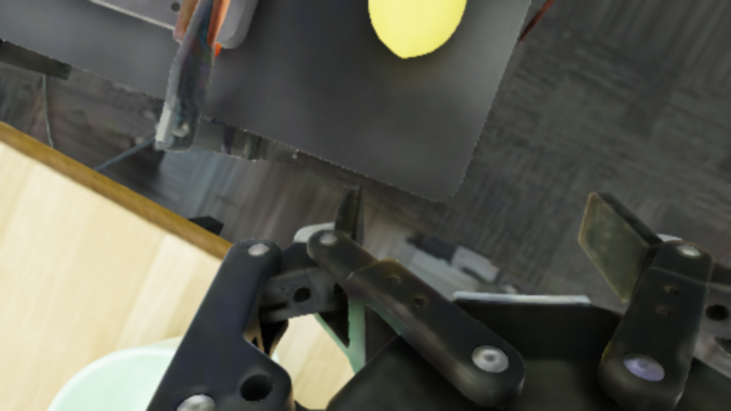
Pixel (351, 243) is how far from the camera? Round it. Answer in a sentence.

Pixel (351, 243) lies at roughly 11 centimeters from the camera.

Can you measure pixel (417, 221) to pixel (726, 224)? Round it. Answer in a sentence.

distance from pixel (417, 221) to pixel (726, 224) is roughly 68 centimeters

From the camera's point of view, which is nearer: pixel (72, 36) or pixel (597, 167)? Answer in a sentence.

Comparing pixel (72, 36) with pixel (597, 167), the nearer to the camera is pixel (72, 36).

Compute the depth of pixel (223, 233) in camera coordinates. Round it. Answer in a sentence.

The estimated depth of pixel (223, 233) from the camera is 108 centimeters.

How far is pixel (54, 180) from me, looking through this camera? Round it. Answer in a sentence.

Pixel (54, 180) lies at roughly 29 centimeters from the camera.

